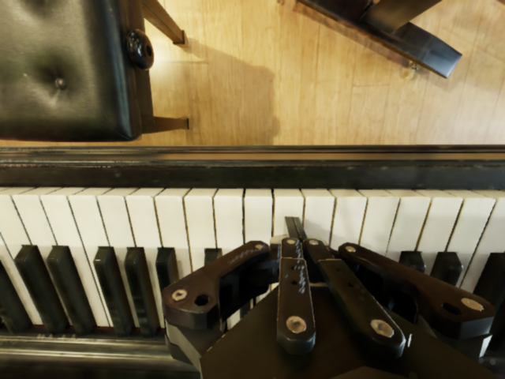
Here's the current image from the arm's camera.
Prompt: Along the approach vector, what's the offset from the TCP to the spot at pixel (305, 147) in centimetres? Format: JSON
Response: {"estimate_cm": 7.6}

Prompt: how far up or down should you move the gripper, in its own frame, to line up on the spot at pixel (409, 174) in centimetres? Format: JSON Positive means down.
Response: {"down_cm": -3.9}

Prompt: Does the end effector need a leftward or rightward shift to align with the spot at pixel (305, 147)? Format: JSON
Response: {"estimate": "right"}

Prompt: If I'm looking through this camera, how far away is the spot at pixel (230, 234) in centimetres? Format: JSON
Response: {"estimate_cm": 17.7}

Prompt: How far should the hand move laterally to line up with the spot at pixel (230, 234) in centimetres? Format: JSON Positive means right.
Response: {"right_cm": -4.8}

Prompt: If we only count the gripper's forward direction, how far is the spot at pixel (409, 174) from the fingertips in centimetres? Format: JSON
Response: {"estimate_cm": 2.2}

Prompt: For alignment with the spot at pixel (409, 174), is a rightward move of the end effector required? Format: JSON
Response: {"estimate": true}

